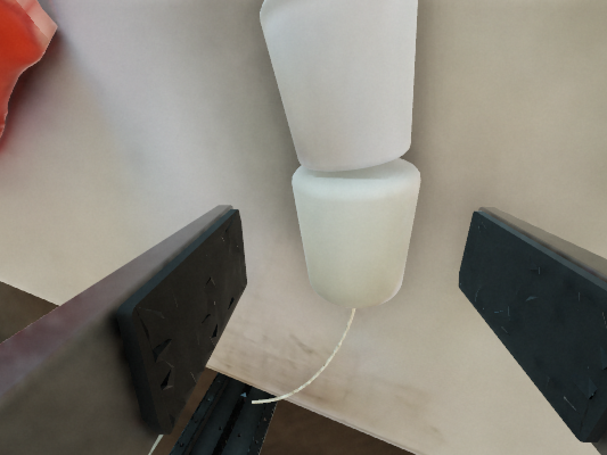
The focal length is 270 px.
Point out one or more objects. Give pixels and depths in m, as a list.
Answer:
- white candle [353, 251]: 0.075 m

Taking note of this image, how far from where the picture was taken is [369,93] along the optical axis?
60 mm

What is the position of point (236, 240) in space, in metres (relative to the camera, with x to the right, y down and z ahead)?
(-0.017, 0.003, 0.073)

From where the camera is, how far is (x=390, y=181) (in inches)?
2.69

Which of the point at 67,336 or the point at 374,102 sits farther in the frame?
the point at 374,102

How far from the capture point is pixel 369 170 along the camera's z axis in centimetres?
7.4

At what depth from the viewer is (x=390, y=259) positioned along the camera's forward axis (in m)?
0.078

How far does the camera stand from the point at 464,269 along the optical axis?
0.242ft

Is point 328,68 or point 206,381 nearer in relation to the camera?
point 328,68

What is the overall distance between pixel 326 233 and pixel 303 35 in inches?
1.80

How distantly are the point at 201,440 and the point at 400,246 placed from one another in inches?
25.24

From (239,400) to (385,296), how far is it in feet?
2.014

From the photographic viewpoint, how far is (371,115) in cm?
6.2

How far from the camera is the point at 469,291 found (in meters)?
0.071

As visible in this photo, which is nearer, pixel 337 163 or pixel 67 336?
pixel 67 336

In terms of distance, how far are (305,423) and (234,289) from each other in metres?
1.743

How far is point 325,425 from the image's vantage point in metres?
1.444

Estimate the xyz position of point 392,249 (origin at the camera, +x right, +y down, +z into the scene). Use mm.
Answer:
(26, 6, 77)
